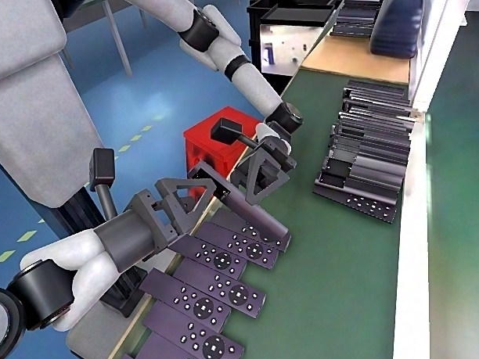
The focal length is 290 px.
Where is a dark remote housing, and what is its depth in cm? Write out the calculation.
Pixel: (249, 215)
Edges: (193, 166), (283, 237)
Size in the image = √((283 - 193)² + (237 - 166)²) = 115 px
Actual size ≈ 16.9 cm
Depth = focal length · actual size / size in the image = 290 · 16.9 / 115 = 42.6 cm
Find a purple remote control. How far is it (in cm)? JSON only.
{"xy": [188, 339], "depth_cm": 45.6}
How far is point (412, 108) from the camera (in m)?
0.832
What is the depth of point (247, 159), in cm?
47.8
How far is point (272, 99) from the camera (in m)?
0.615
